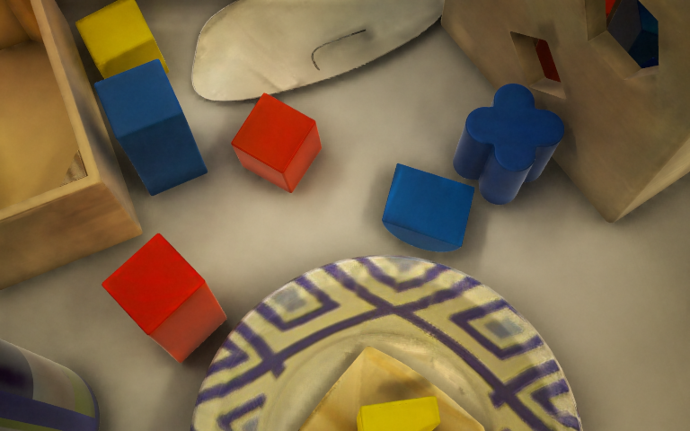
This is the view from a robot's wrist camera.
1. width check, the red block @ column 145, row 295 vs 0.04 m: is it wider
No
2. How wide is the blue block @ column 147, row 120, for grasping purposes?
roughly 0.029 m
3. Tell me the distance between the camera and the blue block @ column 147, row 120.
It's about 0.305 m away.
